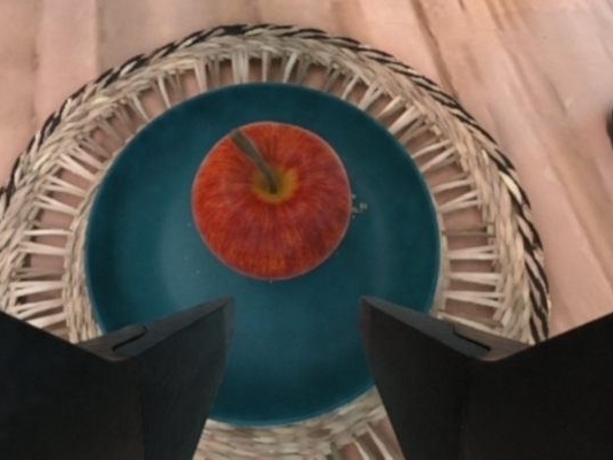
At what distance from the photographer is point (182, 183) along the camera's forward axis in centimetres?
20.8

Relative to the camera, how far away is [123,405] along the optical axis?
4.0cm

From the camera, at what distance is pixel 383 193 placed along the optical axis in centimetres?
21.1

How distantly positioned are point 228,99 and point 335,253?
12.3 centimetres

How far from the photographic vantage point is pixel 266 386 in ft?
0.557

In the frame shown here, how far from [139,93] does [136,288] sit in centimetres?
15.5

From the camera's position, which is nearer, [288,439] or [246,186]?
[246,186]

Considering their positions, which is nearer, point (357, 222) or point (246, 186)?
point (246, 186)

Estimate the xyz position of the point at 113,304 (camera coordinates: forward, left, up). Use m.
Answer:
(0.165, 0.105, -0.040)

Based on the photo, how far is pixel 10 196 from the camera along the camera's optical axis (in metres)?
0.203

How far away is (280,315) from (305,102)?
0.140 metres

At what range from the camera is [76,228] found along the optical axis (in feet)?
0.661

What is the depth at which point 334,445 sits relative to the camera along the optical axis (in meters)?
0.177

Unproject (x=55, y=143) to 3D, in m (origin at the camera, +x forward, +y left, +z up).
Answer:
(0.218, 0.183, 0.064)

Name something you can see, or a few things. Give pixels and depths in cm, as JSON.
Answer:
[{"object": "round woven placemat", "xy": [510, 259], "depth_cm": 21.5}, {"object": "red apple", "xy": [266, 191], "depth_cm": 13.6}]

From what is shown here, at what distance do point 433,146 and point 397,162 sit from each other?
0.176ft

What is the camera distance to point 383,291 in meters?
0.194

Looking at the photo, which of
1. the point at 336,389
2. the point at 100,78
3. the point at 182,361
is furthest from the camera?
the point at 100,78
